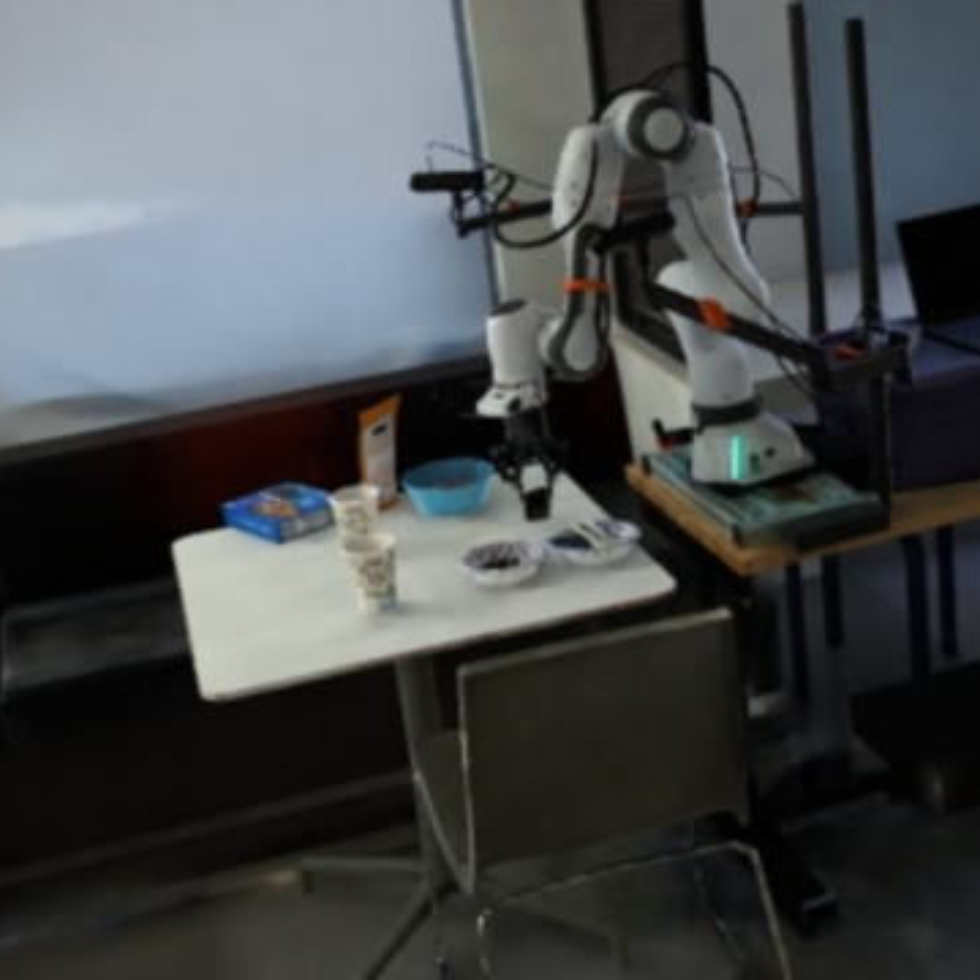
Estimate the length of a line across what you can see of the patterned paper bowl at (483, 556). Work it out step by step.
Real span ≈ 14.1 cm
Opposite edges: (463, 570), (547, 556)
Span in pixels = √((547 - 463)² + (570 - 556)²) = 85 px
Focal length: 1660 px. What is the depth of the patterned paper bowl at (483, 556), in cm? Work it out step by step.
Distance = focal length · real span / span in pixels = 1660 · 14.1 / 85 = 275.4 cm
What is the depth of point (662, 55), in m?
3.415
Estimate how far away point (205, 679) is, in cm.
254.0
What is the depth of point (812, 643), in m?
4.128
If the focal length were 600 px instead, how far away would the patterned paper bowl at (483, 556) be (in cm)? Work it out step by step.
Distance = focal length · real span / span in pixels = 600 · 14.1 / 85 = 99.5 cm
